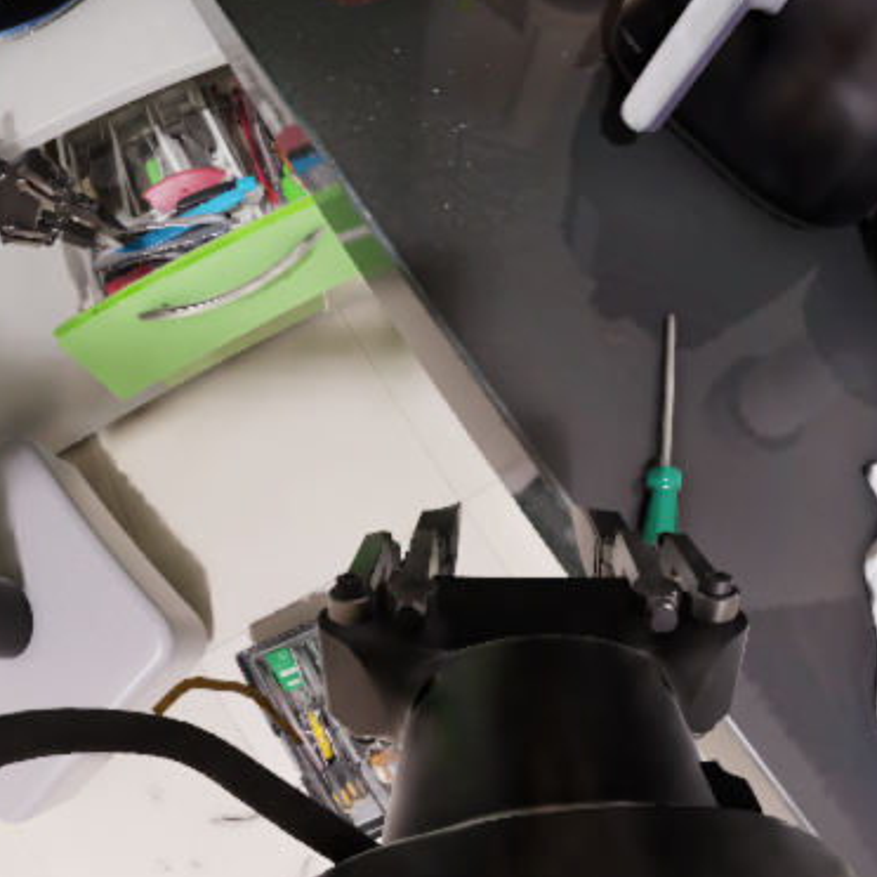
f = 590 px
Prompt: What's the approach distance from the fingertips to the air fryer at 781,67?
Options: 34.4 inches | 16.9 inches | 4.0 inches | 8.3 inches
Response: 4.0 inches

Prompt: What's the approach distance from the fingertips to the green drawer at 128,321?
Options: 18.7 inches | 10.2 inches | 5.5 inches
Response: 10.2 inches

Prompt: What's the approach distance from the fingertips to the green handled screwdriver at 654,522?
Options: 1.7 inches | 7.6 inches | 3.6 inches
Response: 1.7 inches

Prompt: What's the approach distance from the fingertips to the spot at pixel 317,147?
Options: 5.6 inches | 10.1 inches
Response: 5.6 inches

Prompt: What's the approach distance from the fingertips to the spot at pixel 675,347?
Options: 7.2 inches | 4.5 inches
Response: 4.5 inches

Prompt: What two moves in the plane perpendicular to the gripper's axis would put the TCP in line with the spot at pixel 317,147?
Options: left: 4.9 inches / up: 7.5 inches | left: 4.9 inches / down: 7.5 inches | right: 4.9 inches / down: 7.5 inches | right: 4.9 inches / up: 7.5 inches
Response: left: 4.9 inches / up: 7.5 inches

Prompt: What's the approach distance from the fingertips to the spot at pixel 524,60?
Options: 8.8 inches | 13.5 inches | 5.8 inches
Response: 8.8 inches

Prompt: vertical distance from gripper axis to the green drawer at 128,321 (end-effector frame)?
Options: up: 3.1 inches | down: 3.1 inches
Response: up: 3.1 inches

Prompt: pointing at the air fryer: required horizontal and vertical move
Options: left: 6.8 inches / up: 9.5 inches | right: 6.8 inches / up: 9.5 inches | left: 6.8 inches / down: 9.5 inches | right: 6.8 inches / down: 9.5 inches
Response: right: 6.8 inches / up: 9.5 inches

